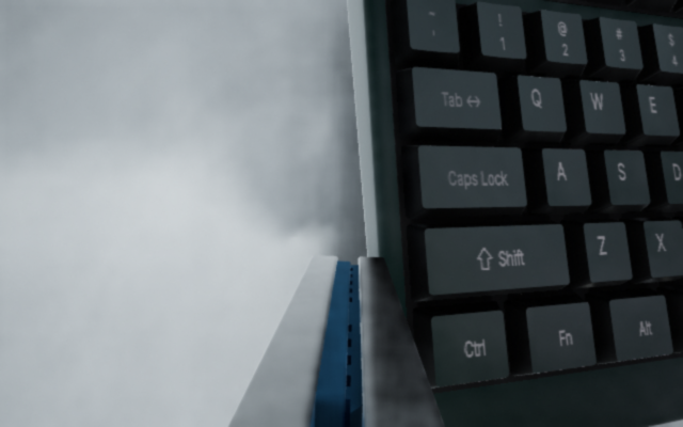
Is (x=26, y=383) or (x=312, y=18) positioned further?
(x=312, y=18)

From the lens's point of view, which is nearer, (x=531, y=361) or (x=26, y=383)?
(x=531, y=361)

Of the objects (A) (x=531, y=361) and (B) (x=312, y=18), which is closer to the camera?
(A) (x=531, y=361)

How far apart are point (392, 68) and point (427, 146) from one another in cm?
2.2

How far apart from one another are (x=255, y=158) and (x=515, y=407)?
10.4 centimetres

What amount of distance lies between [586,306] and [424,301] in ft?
0.132

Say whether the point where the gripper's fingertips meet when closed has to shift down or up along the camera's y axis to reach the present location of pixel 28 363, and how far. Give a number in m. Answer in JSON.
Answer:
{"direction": "down", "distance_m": 0.022}

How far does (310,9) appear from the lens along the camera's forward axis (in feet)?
0.449

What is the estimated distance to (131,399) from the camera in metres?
0.107

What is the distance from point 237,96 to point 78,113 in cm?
4.9

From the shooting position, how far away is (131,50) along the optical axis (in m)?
0.120

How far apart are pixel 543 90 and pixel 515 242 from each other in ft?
0.134

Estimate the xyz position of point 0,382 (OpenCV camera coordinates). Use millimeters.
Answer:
(-95, 47, 101)

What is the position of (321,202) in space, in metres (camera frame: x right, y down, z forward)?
(-0.007, -0.004, 0.128)

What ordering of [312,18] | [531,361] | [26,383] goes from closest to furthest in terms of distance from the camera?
[531,361]
[26,383]
[312,18]

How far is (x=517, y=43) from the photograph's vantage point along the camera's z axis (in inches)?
3.65

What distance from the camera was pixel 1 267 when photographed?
0.342 ft

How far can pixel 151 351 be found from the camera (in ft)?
0.361

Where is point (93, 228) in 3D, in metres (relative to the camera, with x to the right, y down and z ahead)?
(-0.076, 0.005, 0.111)

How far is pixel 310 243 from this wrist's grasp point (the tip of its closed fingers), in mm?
45

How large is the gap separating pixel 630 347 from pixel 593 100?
0.063m

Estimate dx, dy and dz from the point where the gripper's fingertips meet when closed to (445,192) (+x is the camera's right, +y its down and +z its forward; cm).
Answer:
(2.3, -2.6, -0.1)

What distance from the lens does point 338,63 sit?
137mm

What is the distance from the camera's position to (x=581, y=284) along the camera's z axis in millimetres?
90

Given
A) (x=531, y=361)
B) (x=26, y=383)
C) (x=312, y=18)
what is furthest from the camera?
(x=312, y=18)

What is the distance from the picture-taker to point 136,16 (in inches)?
4.80

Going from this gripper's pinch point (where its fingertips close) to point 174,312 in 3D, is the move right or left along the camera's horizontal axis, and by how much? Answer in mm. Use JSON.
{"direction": "left", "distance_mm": 53}
